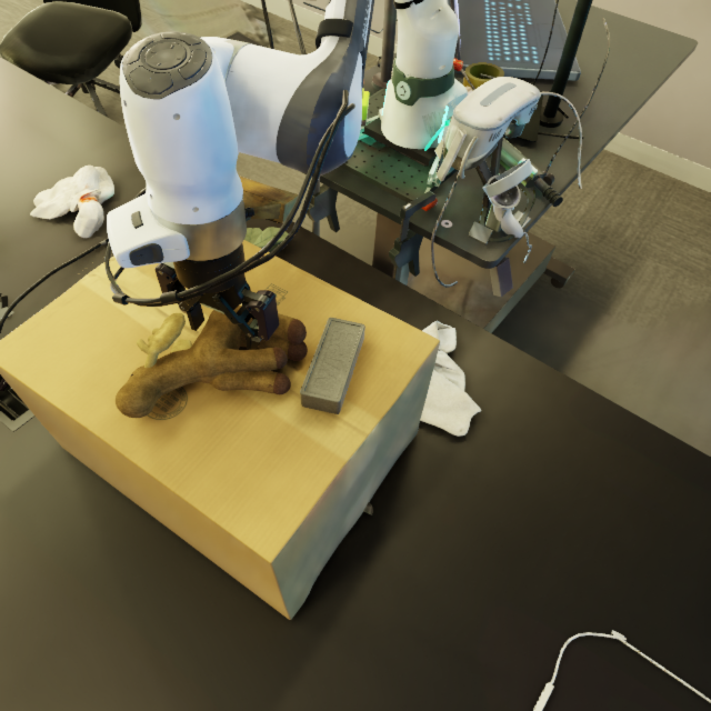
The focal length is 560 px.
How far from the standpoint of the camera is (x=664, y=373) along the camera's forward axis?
6.471 feet

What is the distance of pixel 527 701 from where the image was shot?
2.431 ft

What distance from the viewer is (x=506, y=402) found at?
1.01 m

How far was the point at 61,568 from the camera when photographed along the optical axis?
812mm

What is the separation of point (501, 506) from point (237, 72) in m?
0.72

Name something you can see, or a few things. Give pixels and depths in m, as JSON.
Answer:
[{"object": "white plush toy", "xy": [69, 191], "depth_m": 1.216}, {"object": "brown plush toy", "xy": [231, 367], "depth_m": 0.663}, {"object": "white cable", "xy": [616, 634], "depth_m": 0.790}, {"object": "rectangular block", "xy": [337, 370], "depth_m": 0.683}, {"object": "rounded white equipment", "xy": [484, 110], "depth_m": 0.951}]

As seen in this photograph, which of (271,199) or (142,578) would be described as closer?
(271,199)

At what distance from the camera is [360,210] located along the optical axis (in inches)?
95.06

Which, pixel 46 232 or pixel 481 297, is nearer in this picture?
pixel 46 232

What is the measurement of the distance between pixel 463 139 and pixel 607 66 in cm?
82.6

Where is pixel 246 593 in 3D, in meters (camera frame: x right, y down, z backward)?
(-0.156, 0.340, -0.803)

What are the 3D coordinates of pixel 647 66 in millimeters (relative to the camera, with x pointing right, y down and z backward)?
(785, -779, -1515)

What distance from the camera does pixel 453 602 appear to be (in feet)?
2.65

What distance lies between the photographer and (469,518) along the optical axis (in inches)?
34.76

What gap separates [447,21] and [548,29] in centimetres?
72.2

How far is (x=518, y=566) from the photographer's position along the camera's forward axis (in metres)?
0.84

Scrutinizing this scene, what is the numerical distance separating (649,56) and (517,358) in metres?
1.08

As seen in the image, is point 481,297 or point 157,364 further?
point 481,297
